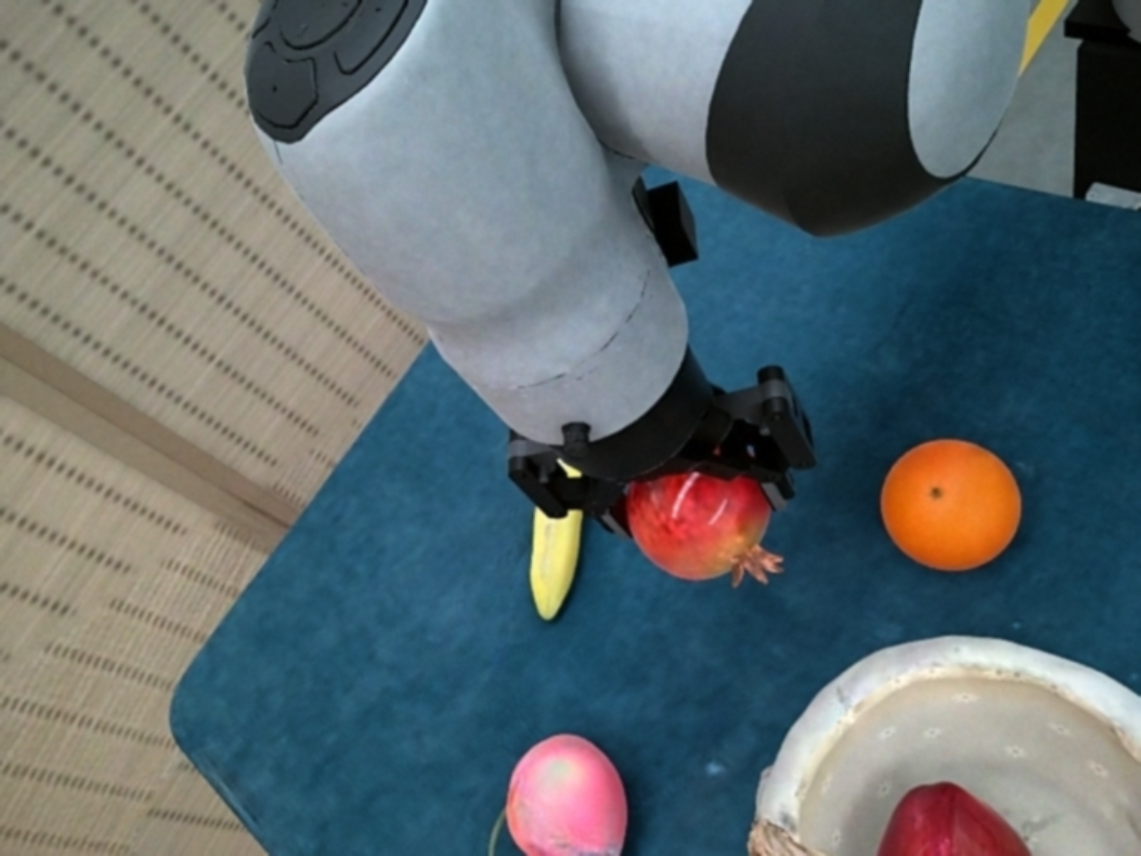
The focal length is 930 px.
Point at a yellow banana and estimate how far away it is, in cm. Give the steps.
Location: (548, 598)
Edge pixels: (532, 562), (576, 565)
Size in pixels = sqrt((576 - 532)^2 + (565 - 562)^2) = 44 px
True size ≈ 3.2 cm
Distance from the camera = focal length * true size / size in pixels = 930 * 3.2 / 44 = 67.6 cm
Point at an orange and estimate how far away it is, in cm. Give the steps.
Location: (941, 528)
Edge pixels: (950, 439), (950, 570)
Size in pixels = 570 - 439 = 131 px
True size ≈ 7.7 cm
Distance from the camera = focal length * true size / size in pixels = 930 * 7.7 / 131 = 54.7 cm
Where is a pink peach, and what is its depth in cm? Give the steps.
Location: (559, 807)
Edge pixels: (508, 795), (623, 795)
Size in pixels = 623 - 508 = 115 px
True size ≈ 7.0 cm
Distance from the camera = focal length * true size / size in pixels = 930 * 7.0 / 115 = 56.6 cm
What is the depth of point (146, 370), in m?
1.01
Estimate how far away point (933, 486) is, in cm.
54.0
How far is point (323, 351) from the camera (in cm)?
117.1
